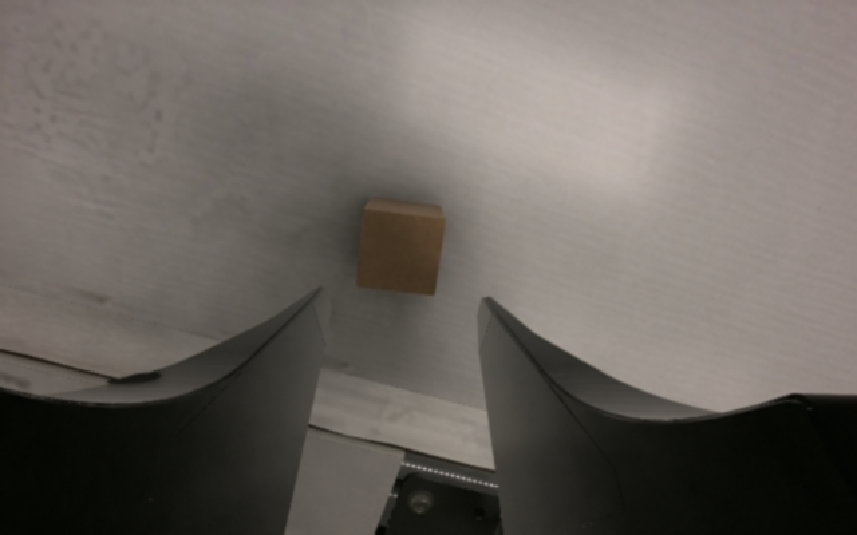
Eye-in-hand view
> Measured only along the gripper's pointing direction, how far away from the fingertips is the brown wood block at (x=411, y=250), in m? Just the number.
0.021
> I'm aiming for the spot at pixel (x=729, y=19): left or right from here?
right
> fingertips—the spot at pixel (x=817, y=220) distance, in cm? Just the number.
18.1
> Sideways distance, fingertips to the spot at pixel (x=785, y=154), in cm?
15.2 to the right
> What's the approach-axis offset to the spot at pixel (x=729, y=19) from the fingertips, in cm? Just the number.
9.3
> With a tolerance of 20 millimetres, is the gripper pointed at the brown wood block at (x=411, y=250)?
Yes.
